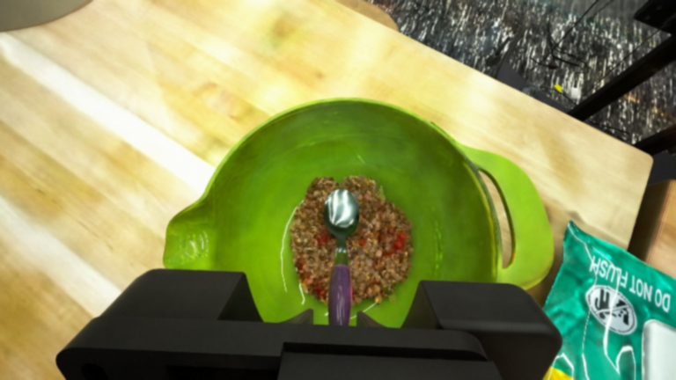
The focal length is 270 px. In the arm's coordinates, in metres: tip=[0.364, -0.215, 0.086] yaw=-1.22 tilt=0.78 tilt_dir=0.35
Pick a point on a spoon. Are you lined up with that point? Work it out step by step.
Spoon: at (347, 208)
Going straight down, the gripper lands at: (335, 313)
Offset right in the picture: about 0.007 m
Offset up in the picture: about 0.083 m
Picture right, in the arm's axes = (cos(yaw), sin(yaw)) = (cos(-1.22), sin(-1.22)) = (0.344, -0.939)
Picture up, in the arm's axes = (-sin(yaw), cos(yaw)) = (0.939, 0.344)
Move = offset right * picture right + offset up * picture up = 0.007 * (0.344, -0.939) + 0.083 * (0.939, 0.344) = (0.080, 0.022) m
New position = tip + move = (0.364, -0.215) + (0.080, 0.022) = (0.444, -0.193) m
Distance to move = sqrt(0.080^2 + 0.022^2) = 0.083 m
Lined up (within 0.02 m)? 0.083 >= 0.02, so no
